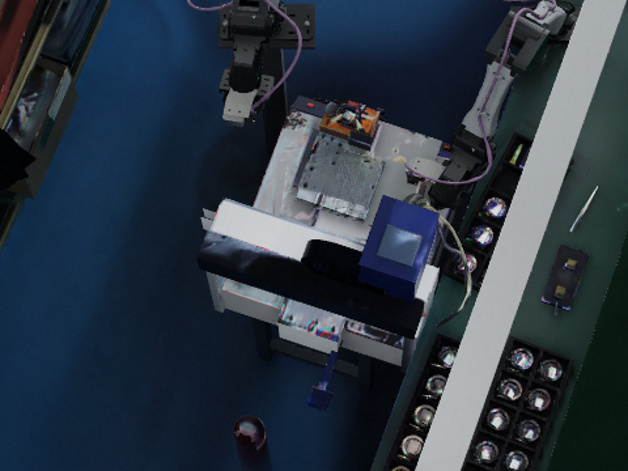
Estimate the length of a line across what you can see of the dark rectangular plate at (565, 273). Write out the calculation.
Actual size: about 13.5 cm
Endpoints: (554, 307), (575, 248)
Apparent size = sqrt((575 - 554)^2 + (307 - 248)^2) = 63 px
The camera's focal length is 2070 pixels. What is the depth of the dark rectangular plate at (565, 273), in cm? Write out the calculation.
Depth = focal length * actual size / apparent size = 2070 * 13.5 / 63 = 443.6 cm
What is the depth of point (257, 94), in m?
4.116
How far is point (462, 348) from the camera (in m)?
3.394
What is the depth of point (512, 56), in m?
4.068
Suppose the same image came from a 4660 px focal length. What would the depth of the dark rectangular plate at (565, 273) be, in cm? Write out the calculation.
Depth = focal length * actual size / apparent size = 4660 * 13.5 / 63 = 998.6 cm
